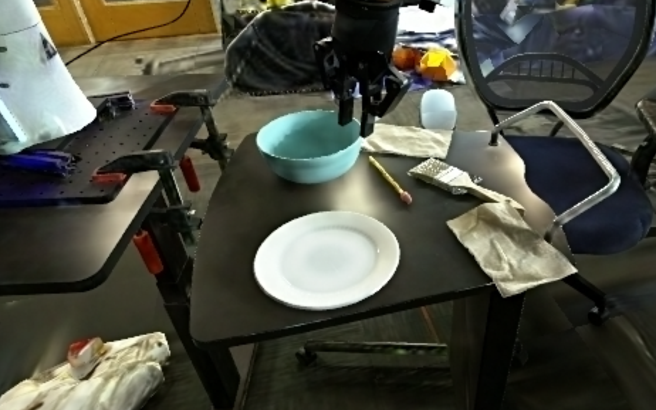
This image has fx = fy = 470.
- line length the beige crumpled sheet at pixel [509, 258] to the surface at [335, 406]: 806 millimeters
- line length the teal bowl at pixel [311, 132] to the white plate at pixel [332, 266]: 329 millimeters
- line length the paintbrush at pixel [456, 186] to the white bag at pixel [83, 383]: 1076 millimeters
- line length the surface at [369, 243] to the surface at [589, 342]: 980 millimeters
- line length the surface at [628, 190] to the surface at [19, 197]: 1197 millimeters
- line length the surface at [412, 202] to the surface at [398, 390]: 710 millimeters
